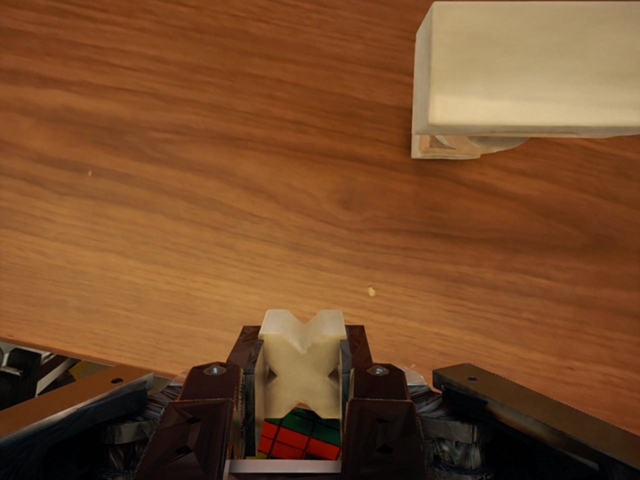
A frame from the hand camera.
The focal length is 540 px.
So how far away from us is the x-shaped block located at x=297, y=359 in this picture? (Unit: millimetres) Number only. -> 145
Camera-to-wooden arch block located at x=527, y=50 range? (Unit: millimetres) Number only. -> 125
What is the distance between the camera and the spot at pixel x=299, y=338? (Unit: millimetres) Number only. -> 152
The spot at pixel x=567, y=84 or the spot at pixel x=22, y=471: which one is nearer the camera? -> spot at pixel x=22, y=471
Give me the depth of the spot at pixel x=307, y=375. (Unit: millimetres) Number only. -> 145
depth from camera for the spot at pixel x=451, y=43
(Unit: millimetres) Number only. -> 126
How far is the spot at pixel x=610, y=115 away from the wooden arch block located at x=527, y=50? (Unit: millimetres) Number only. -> 24
